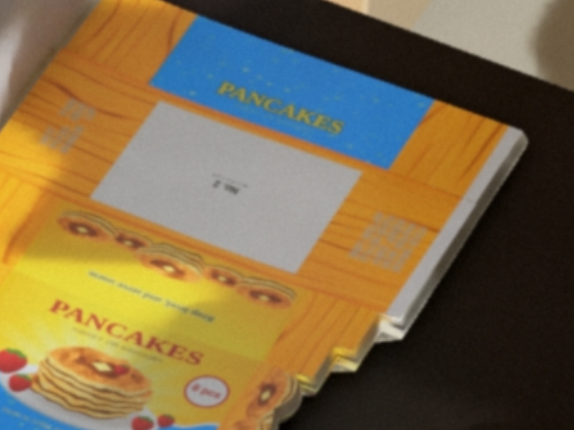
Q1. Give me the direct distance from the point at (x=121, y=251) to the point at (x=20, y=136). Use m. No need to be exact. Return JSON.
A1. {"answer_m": 0.1}

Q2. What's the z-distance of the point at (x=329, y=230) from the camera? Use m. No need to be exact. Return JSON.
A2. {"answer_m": 3.1}

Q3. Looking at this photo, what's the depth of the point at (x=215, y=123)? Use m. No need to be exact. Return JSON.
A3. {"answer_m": 3.2}

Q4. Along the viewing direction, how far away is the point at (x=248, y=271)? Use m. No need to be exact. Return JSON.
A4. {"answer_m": 3.1}

